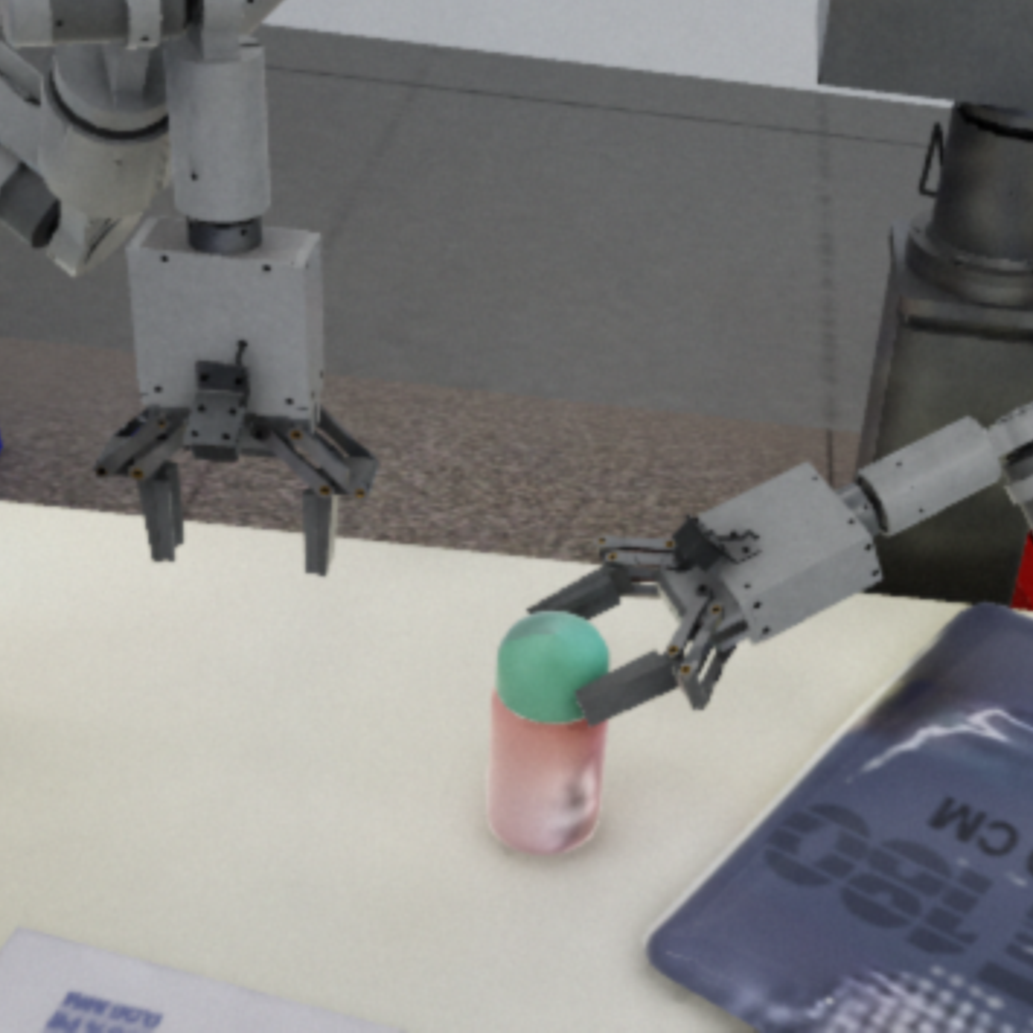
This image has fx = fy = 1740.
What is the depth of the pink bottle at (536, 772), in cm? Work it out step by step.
Real size ≈ 7.5 cm
Edge pixels: (486, 768), (604, 779)
Size in the image = √((604 − 486)² + (779 − 768)²) = 119 px
Depth = focal length × real size ÷ size in the image = 1740 × 7.5 ÷ 119 = 109.7 cm
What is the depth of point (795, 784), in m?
1.17
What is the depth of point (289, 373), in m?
0.92
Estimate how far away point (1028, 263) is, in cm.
134.6
